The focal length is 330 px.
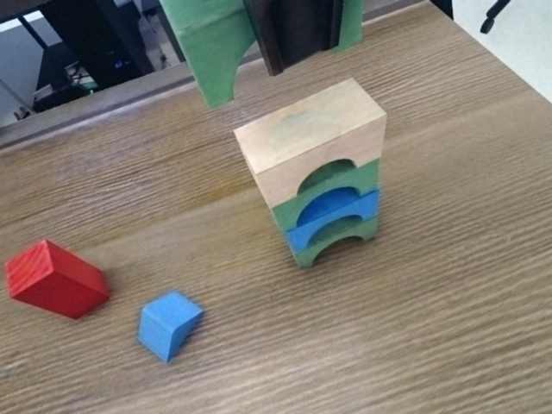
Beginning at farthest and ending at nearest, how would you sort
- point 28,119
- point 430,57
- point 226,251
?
point 28,119 → point 430,57 → point 226,251

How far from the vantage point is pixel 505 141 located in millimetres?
261

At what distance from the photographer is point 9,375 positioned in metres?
0.24

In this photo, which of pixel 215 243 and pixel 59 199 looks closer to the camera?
pixel 215 243

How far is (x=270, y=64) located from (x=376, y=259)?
6.59 inches

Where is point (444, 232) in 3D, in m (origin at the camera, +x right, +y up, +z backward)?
(0.118, -0.018, -0.232)

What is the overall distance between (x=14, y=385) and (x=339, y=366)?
225 mm

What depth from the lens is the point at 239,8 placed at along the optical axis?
0.314ft

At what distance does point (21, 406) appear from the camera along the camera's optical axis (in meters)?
0.22

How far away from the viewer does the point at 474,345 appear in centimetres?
19.3

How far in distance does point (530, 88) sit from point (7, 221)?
48.8 centimetres

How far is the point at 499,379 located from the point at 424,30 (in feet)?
1.07

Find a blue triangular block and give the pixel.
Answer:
(164, 335)

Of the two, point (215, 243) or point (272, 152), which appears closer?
point (272, 152)

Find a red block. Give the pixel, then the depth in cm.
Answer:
(35, 270), 20.6 cm

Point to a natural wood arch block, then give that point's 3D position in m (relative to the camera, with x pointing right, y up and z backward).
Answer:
(304, 141), at (0.012, 0.028, -0.140)

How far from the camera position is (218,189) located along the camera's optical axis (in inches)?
11.36

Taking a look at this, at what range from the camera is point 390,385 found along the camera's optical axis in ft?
0.63

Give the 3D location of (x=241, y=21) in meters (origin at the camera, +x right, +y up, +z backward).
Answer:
(-0.010, 0.055, -0.098)

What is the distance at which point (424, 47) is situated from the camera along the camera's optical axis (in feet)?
1.10
